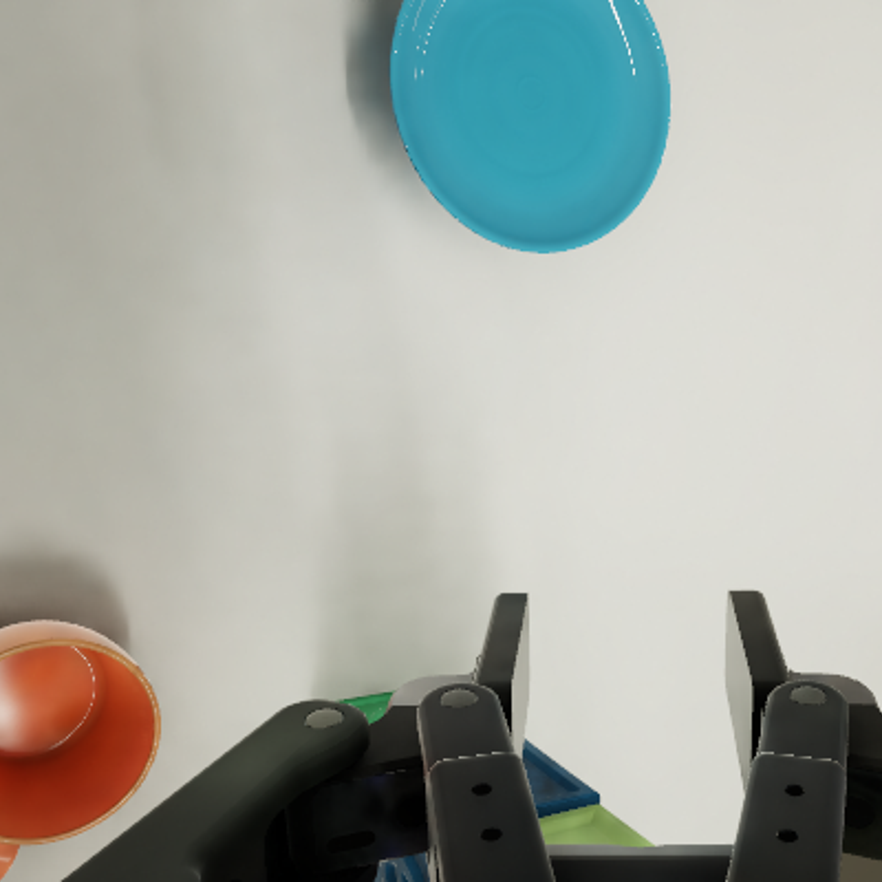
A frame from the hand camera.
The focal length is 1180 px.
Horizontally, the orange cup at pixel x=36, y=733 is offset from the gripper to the left.
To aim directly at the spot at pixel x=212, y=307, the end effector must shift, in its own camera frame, up.
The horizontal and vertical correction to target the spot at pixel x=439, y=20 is 55 millimeters left and 116 millimeters up.
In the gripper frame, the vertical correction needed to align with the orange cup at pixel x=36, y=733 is 89 millimeters down.
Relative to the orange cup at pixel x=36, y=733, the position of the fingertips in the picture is higher.
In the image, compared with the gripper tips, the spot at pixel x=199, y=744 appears lower.
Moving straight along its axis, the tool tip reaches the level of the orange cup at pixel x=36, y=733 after 117 millimeters.
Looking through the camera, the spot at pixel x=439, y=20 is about 350 millimeters away.
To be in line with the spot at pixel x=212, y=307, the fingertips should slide 128 millimeters left.
